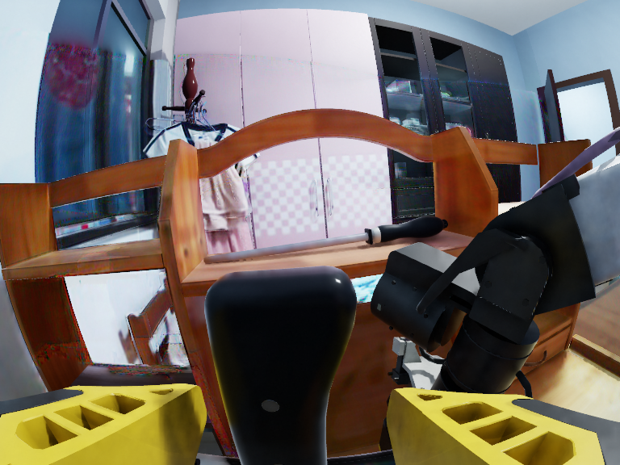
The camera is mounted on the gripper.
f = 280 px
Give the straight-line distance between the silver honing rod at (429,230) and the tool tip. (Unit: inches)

12.0 inches.

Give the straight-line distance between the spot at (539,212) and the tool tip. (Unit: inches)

5.2 inches.

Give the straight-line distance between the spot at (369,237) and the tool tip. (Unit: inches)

10.5 inches.

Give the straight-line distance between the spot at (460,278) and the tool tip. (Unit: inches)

5.4 inches.

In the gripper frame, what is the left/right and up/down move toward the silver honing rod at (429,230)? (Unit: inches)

Right: 6.1 inches, up: 0.8 inches.

